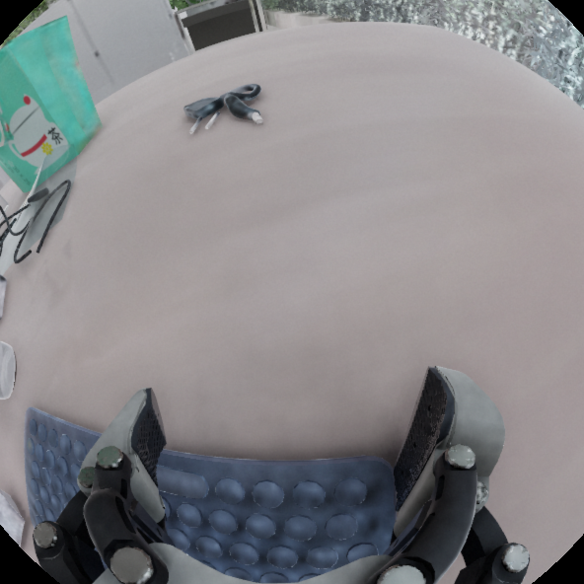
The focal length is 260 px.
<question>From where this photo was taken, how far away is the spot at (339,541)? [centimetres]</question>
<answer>7.5 cm.</answer>
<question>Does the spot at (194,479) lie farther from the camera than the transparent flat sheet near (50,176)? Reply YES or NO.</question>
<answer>NO.</answer>
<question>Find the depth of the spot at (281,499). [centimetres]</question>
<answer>8.7 cm.</answer>
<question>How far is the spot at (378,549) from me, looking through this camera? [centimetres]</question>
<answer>7.0 cm.</answer>
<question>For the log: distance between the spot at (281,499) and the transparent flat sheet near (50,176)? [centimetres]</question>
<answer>46.5 cm.</answer>
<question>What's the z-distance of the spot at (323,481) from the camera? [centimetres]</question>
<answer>9.0 cm.</answer>
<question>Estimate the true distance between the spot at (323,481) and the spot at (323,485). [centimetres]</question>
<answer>0.2 cm.</answer>
